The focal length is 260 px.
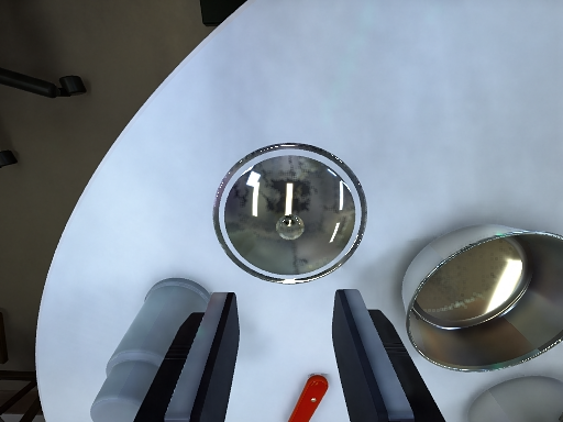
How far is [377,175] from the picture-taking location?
142 millimetres

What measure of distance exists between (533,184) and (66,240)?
277mm

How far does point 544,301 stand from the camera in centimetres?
15.9

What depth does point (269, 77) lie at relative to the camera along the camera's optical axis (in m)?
0.124

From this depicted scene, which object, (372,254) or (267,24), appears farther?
(372,254)

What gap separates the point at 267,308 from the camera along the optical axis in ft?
0.585

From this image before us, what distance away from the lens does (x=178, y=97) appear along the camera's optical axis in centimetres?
12.7

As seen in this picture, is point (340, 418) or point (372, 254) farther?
point (340, 418)

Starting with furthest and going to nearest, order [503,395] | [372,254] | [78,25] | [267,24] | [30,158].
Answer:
[30,158]
[78,25]
[503,395]
[372,254]
[267,24]

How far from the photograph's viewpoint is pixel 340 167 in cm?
14.0

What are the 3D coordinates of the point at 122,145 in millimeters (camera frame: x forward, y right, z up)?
(137, -85, 35)

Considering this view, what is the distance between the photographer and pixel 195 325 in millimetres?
68

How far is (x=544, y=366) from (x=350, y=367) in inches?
9.68

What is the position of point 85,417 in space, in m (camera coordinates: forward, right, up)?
(0.228, -0.175, -0.184)

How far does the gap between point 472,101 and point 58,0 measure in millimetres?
1042

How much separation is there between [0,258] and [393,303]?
147.7cm

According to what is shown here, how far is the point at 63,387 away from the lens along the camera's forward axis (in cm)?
21.2
